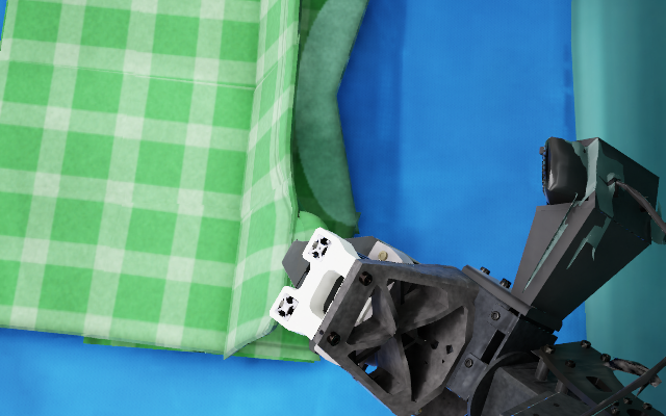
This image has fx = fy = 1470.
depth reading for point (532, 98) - 88 cm
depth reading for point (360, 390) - 82 cm
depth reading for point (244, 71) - 86 cm
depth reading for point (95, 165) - 84 cm
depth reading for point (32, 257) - 81 cm
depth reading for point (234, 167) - 84 cm
